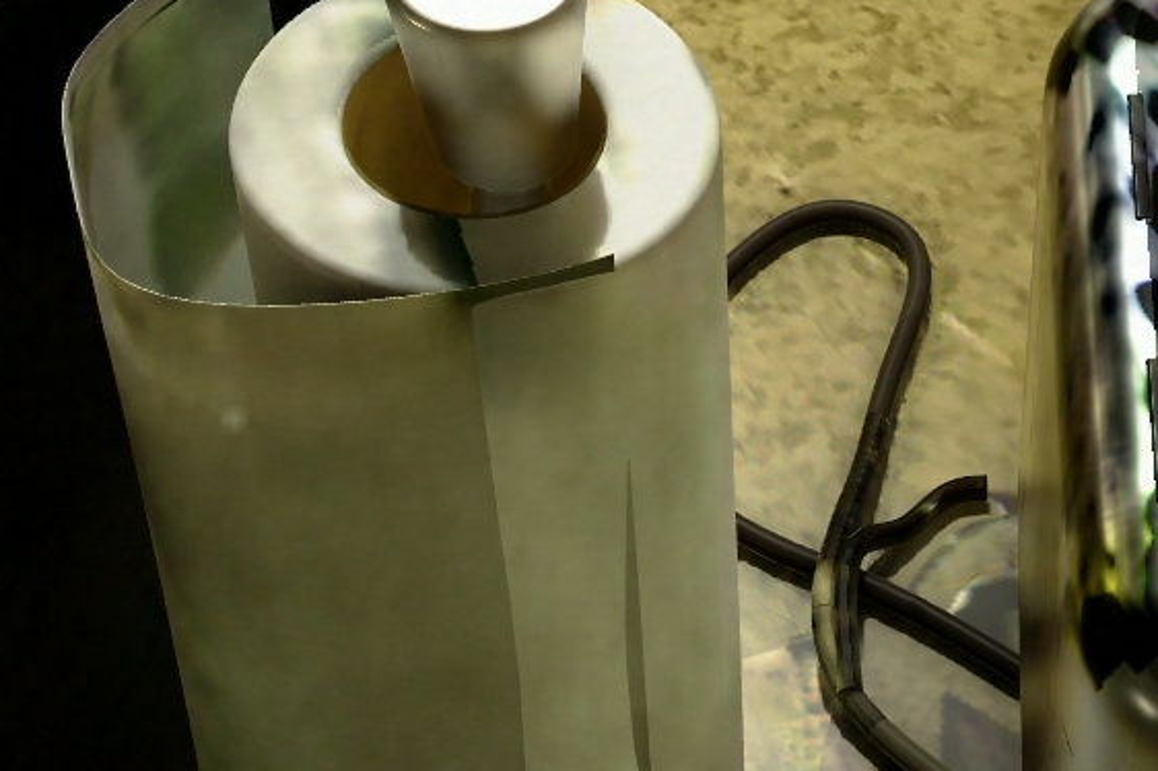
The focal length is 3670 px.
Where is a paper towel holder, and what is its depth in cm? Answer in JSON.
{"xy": [501, 64], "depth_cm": 59.0}
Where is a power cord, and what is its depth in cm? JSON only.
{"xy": [827, 213], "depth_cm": 101.2}
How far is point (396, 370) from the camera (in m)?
0.598
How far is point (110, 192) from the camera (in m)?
0.654
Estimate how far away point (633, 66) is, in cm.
62.1
